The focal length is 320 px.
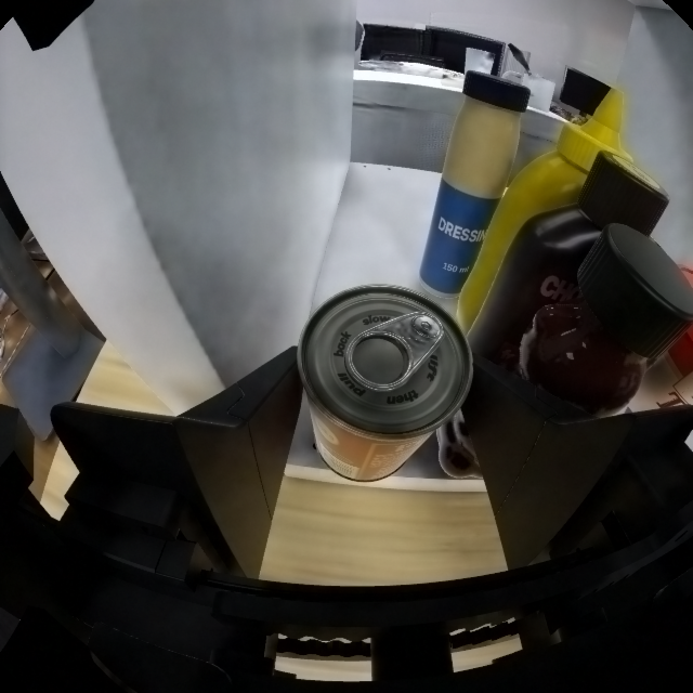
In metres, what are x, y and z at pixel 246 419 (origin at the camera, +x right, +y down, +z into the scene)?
(-0.020, 0.014, 0.060)

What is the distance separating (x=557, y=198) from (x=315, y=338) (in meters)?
0.12

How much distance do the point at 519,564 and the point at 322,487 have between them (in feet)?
0.50

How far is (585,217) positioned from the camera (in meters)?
0.09

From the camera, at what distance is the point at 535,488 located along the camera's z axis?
61 millimetres

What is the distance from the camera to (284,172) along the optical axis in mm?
121

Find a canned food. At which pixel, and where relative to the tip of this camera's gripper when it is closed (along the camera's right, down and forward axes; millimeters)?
[407, 365], offset (8, 0, -15)

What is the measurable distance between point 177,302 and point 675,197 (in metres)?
0.40

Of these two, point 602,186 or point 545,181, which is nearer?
point 602,186

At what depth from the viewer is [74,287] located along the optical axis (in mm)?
61

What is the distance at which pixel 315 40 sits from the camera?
0.12 m

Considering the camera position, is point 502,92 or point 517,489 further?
point 502,92

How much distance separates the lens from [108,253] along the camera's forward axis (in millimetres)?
51

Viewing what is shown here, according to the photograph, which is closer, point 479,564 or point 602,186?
point 602,186

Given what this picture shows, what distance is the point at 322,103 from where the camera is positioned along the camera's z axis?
16.4 cm

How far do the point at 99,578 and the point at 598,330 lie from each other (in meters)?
0.12

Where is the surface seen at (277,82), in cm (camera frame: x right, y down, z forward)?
(-2.5, -9.6, 8.8)

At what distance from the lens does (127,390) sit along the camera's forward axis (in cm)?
22.9
